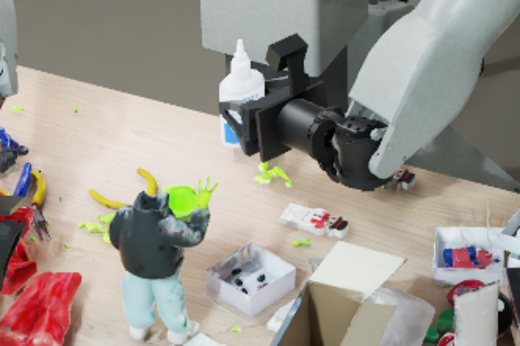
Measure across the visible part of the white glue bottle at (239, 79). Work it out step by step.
Actual span: about 4.7 cm
Endpoints: (223, 79), (263, 79)
Apparent span = 263 - 223 = 40 px
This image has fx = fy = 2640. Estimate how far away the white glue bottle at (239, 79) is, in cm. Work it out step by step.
Distance = focal length * actual span / apparent span = 2640 * 4.7 / 40 = 310.2 cm
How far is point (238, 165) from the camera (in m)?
3.142
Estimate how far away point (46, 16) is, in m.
4.770
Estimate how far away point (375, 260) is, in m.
2.723
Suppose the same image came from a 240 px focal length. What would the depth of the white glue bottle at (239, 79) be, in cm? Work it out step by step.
Distance = focal length * actual span / apparent span = 240 * 4.7 / 40 = 28.2 cm
